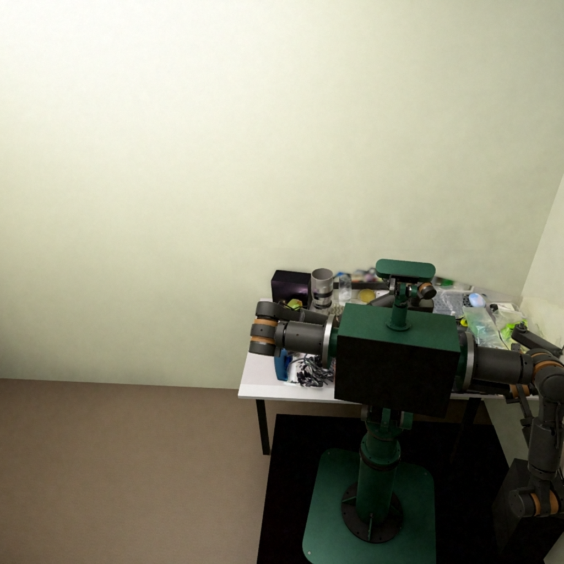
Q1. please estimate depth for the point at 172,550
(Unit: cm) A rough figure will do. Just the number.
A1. 185

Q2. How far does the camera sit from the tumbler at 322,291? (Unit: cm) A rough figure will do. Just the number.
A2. 187

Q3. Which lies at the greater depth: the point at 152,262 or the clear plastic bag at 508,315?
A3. point at 152,262

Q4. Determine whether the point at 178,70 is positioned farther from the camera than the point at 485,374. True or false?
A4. true

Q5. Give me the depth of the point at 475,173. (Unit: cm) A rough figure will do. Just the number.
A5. 167

